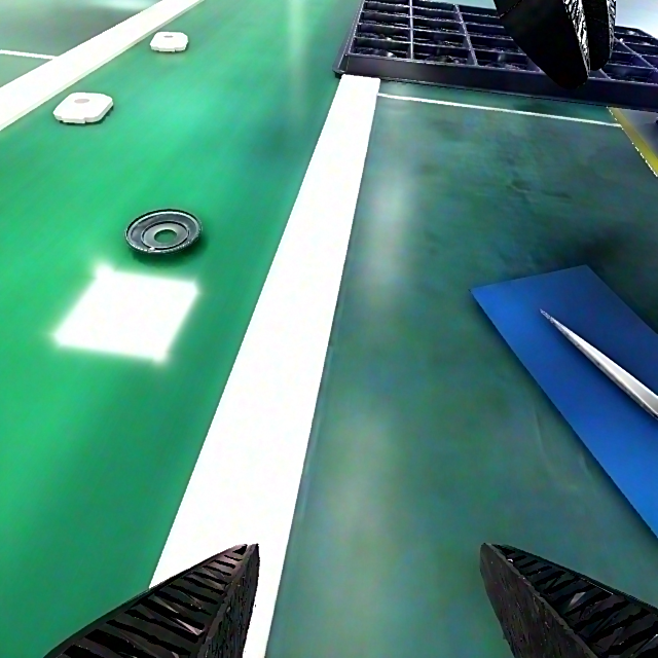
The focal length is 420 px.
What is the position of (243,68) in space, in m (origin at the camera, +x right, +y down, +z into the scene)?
(-0.095, -0.289, 0.462)

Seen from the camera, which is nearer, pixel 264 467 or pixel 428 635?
pixel 428 635

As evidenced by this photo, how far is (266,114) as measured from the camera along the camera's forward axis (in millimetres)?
387

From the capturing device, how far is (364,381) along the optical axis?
0.641 feet

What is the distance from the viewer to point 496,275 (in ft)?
0.82

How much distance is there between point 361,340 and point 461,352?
5.1cm

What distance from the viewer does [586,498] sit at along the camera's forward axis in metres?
0.17

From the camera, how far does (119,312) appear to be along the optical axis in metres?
0.22

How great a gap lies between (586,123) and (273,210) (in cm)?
33.5

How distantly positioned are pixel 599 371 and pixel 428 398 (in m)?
0.09

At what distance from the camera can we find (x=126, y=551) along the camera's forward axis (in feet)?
0.48

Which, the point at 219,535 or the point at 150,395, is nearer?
the point at 219,535

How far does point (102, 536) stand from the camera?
5.89 inches

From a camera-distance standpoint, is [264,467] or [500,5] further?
[500,5]

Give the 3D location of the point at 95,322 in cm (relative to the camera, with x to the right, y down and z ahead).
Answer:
(-12.0, -0.3, 21.4)

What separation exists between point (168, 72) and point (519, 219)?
39.1cm

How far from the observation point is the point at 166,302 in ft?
0.74
